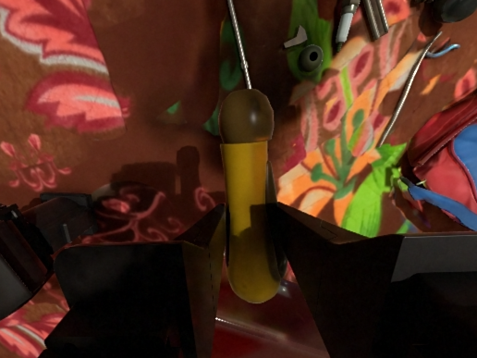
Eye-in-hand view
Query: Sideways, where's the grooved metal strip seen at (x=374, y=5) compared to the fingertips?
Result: 14 cm to the right.
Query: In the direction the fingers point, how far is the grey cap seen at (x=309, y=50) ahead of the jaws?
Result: ~12 cm.
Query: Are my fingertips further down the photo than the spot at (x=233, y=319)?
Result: No.
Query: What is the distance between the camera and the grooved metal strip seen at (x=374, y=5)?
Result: ~17 cm.
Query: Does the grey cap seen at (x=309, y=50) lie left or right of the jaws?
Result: Right.
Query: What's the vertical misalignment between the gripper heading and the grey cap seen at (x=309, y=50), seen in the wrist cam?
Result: 13 cm up.
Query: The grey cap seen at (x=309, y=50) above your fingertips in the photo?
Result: Yes.
